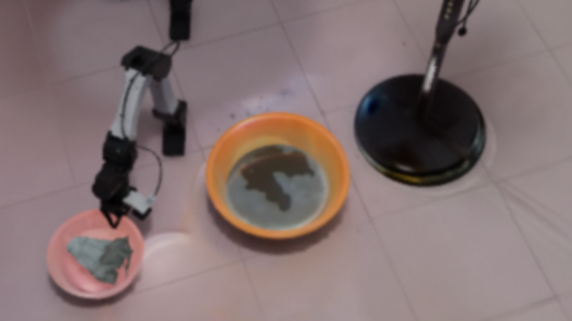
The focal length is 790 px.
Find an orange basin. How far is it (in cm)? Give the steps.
Pixel: (273, 155)
Edge pixels: (205, 175), (349, 175)
Apparent size = 349 - 205 = 144 px
True size ≈ 41.4 cm
Distance from the camera = focal length · true size / apparent size = 790 · 41.4 / 144 = 227.1 cm
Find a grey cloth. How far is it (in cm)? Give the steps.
Pixel: (105, 252)
Edge pixels: (99, 239), (100, 282)
Apparent size = √((100 - 99)² + (282 - 239)²) = 43 px
True size ≈ 12.5 cm
Distance from the camera = focal length · true size / apparent size = 790 · 12.5 / 43 = 229.7 cm
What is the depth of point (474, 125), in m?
2.445
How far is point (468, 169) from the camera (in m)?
2.409
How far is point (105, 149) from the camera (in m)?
2.084
